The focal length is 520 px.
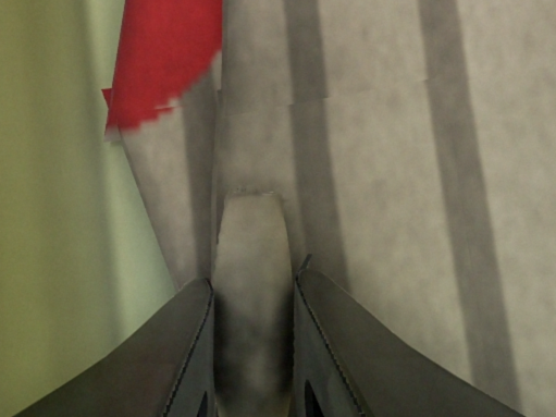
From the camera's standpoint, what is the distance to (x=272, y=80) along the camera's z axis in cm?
9.9

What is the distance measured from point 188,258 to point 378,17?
0.06 m

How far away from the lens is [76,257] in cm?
10.5

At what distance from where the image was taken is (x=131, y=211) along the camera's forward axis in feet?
0.35

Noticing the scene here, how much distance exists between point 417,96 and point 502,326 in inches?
1.78

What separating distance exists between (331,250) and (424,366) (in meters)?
0.05

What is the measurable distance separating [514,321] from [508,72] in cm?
4.6

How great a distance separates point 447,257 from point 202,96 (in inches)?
2.21

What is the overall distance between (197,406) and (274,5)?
0.243 feet

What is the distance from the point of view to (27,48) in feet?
0.35

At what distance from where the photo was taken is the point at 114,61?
0.354ft

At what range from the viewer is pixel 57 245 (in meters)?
0.10

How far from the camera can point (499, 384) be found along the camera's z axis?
3.85 inches

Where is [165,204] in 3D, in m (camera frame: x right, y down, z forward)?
(-0.022, -0.001, 0.101)

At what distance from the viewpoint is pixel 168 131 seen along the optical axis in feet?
0.34

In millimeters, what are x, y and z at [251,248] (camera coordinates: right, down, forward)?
(-4, 6, 80)

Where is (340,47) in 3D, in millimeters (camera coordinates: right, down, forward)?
(12, -31, 100)

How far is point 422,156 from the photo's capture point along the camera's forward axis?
0.325ft
